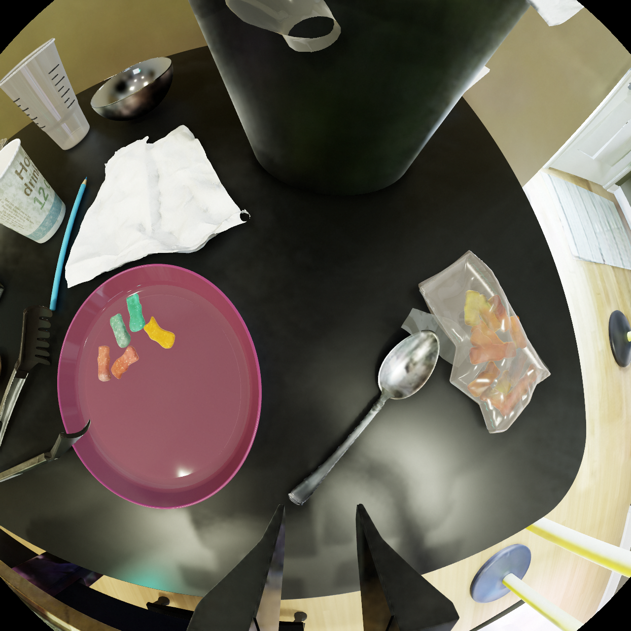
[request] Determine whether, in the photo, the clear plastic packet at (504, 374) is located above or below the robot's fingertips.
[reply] above
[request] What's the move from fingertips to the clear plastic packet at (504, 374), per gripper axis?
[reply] 142 millimetres to the right, 55 millimetres up and 60 millimetres forward
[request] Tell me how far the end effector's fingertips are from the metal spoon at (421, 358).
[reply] 129 millimetres
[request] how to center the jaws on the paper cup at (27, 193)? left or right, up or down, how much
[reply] 297 millimetres to the left and 226 millimetres up
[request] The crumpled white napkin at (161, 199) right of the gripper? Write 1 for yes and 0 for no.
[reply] 0
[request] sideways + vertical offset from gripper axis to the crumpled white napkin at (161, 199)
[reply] 149 millimetres to the left and 211 millimetres up
